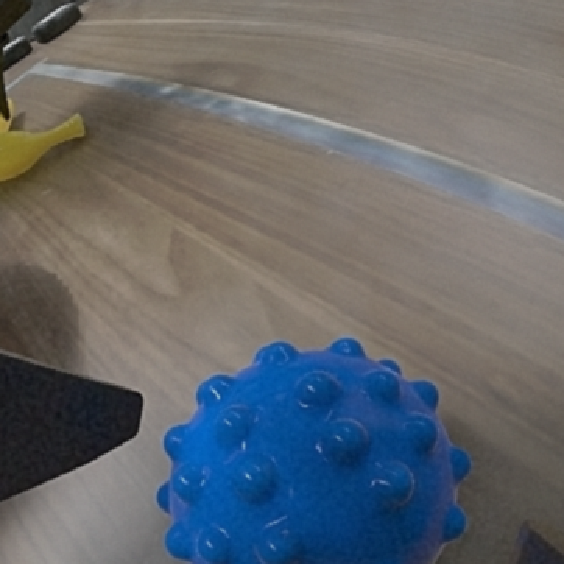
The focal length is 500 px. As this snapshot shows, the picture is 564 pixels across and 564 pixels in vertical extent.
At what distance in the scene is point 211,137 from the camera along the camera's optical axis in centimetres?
25.5

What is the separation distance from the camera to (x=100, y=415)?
0.327ft

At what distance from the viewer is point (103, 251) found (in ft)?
0.726

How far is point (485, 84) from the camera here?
0.718ft

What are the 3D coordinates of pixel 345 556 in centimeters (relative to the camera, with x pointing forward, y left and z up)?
(6.9, -1.0, -4.2)

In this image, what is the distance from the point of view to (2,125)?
0.356 meters

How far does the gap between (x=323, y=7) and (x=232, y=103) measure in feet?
0.449

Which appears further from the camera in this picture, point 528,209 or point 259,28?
point 259,28

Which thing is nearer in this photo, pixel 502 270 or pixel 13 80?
pixel 502 270

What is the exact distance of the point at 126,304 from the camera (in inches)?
7.63

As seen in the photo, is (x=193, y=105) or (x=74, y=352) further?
(x=193, y=105)

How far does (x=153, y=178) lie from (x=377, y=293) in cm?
14.1

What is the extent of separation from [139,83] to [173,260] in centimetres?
20.8

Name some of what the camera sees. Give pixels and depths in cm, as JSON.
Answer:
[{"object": "blue spiky ball", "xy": [345, 519], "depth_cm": 7.0}]

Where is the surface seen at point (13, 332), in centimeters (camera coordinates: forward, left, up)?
(20.7, 12.3, -2.2)

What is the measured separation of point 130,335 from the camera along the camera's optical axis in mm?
182

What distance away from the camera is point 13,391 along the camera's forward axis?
0.082 metres

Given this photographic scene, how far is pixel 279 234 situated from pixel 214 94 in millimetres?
142
